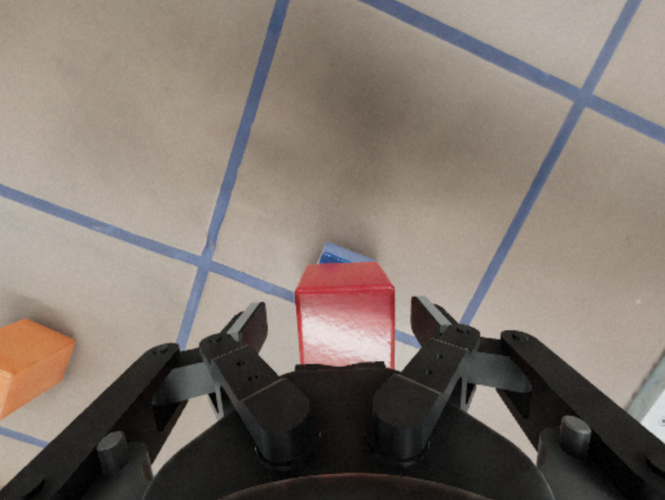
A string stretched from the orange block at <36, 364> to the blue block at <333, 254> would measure 26.0 cm.
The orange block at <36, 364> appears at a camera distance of 20.6 cm.
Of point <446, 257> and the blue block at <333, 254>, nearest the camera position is the blue block at <333, 254>.
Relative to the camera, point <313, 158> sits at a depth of 20.5 cm.
